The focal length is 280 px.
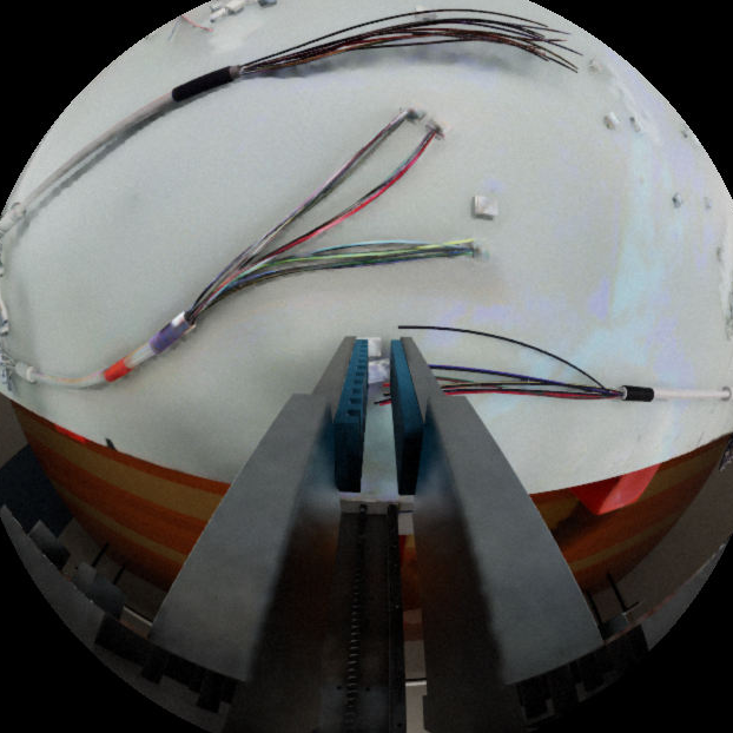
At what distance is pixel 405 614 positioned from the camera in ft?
3.610

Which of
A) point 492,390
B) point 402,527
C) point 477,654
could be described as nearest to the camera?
point 477,654

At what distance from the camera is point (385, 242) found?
0.281ft

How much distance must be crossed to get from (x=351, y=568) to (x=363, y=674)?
0.671 ft

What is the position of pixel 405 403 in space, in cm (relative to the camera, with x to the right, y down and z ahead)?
(0.7, 0.6, 4.7)

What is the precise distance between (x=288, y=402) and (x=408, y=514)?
68.0cm

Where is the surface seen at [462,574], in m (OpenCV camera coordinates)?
(0.008, 0.017, 0.017)

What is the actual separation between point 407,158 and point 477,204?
0.029 meters

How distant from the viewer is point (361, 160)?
2.95 inches

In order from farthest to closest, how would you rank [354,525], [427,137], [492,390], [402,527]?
[402,527], [354,525], [492,390], [427,137]

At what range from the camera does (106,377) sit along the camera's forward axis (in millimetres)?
104

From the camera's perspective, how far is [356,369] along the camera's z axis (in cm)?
6.2

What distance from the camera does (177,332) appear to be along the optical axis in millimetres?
96

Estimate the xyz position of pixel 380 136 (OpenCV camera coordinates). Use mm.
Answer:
(4, -79, 71)

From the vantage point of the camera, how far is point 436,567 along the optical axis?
0.025 metres

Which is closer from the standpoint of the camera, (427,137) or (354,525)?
(427,137)

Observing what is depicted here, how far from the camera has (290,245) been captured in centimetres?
8.6

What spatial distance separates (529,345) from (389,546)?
471 millimetres

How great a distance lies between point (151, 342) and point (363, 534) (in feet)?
1.583

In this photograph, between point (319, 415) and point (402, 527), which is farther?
point (402, 527)

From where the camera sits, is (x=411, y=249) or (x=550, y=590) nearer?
(x=550, y=590)

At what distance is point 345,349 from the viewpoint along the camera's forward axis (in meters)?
0.074
